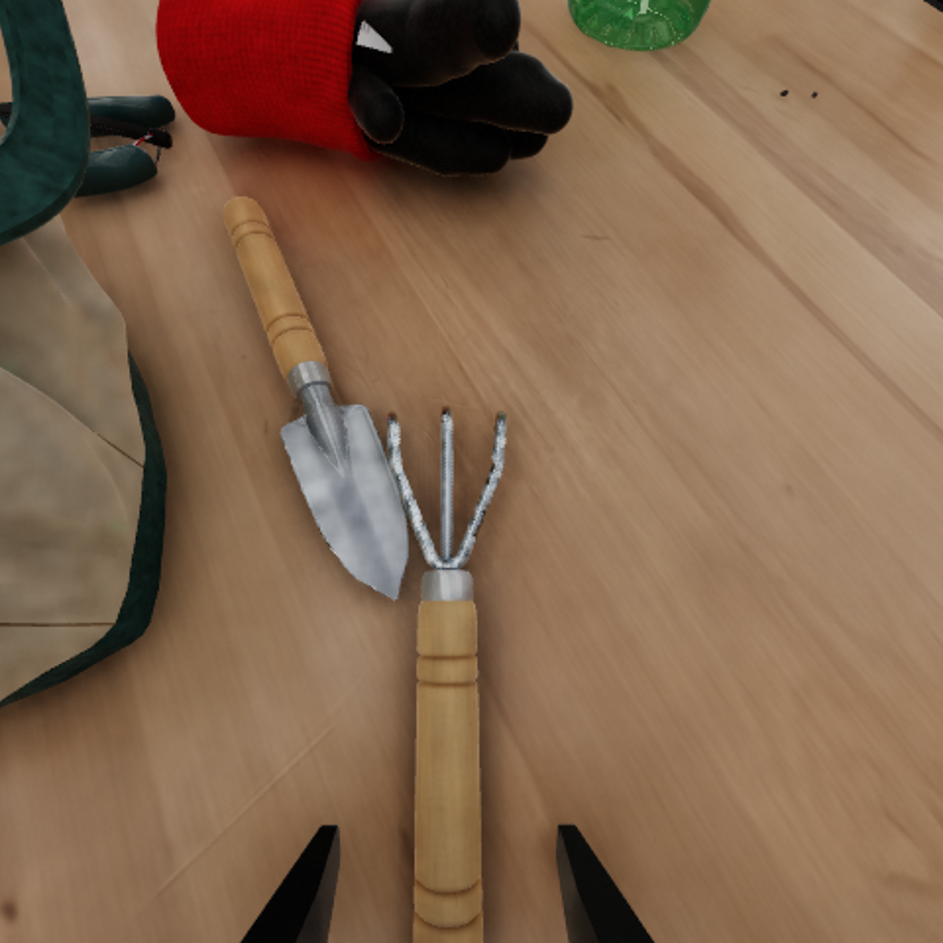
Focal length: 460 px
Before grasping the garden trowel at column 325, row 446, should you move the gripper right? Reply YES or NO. NO
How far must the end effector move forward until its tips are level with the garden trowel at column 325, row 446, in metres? 0.079 m
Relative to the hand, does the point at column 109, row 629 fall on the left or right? left
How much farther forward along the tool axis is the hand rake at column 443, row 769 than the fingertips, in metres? 0.015 m
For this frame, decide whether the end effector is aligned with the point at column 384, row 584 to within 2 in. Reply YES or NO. YES
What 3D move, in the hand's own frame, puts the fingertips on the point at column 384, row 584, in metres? 0.021 m to the left, 0.032 m up, 0.054 m forward
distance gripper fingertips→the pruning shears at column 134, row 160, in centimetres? 27.6 cm
